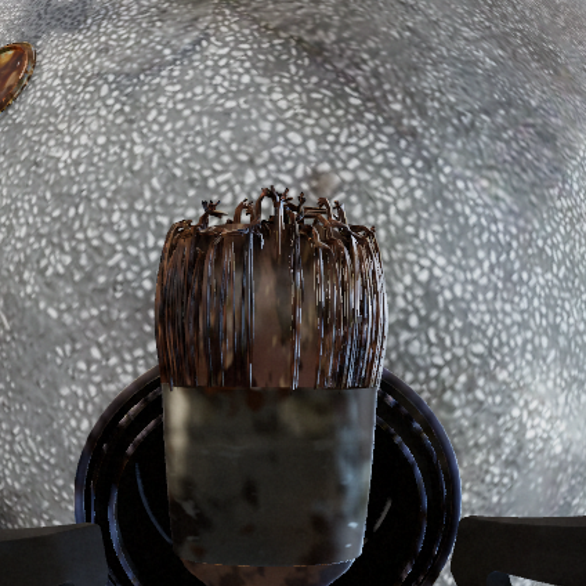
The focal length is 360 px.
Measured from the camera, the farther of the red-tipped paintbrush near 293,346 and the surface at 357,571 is the surface at 357,571.
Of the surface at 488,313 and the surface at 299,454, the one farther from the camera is the surface at 488,313.
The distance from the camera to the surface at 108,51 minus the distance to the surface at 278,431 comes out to 15.7 cm.
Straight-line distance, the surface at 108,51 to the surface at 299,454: 31.6 cm.
